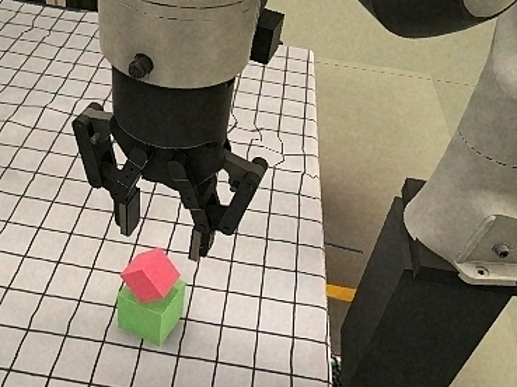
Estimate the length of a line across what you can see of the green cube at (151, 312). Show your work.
Actual span ~ 6.7 cm
Endpoints: (118, 312), (182, 312)
Span in the image = 182 - 118 = 64 px
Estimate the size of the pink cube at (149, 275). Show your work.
Actual span ~ 4.6 cm
Endpoints: (131, 290), (170, 260)
Span in the image = sqrt((170 - 131)**2 + (290 - 260)**2) = 49 px
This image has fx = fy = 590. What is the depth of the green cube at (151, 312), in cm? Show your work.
Depth = focal length * actual span / span in the image = 590 * 6.7 / 64 = 61.8 cm
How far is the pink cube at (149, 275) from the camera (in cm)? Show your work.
Depth = focal length * actual span / span in the image = 590 * 4.6 / 49 = 55.4 cm
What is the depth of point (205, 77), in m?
0.315
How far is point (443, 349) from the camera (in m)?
0.816
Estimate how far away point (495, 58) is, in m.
0.593
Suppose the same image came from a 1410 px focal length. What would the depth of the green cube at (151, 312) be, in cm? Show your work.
Depth = focal length * actual span / span in the image = 1410 * 6.7 / 64 = 147.6 cm
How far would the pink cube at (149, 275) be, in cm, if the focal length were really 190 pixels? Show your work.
Depth = focal length * actual span / span in the image = 190 * 4.6 / 49 = 17.8 cm
